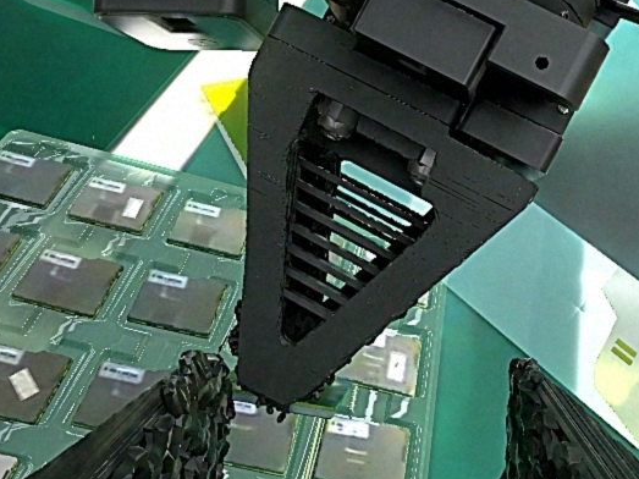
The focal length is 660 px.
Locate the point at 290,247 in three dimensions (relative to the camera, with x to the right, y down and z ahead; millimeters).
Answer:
(-6, 1, 157)

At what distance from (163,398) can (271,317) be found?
79 millimetres

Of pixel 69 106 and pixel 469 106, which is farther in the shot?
pixel 69 106

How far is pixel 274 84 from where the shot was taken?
0.141 m

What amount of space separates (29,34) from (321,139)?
0.283 m

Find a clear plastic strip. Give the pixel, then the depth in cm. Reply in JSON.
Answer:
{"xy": [567, 326], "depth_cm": 29.3}

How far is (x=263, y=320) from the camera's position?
0.524ft

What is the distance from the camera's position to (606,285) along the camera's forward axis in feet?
1.020

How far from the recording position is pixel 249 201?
0.502 ft

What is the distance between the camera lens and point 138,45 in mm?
375

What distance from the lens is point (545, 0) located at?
137 mm

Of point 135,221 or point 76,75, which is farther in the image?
point 76,75

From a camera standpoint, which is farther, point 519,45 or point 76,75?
point 76,75

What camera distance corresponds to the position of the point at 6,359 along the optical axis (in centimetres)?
24.4

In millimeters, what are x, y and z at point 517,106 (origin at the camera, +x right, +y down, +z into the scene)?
(40, -27, 128)

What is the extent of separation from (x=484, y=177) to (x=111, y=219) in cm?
19.3

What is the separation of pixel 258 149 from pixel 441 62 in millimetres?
48

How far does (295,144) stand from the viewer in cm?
14.9
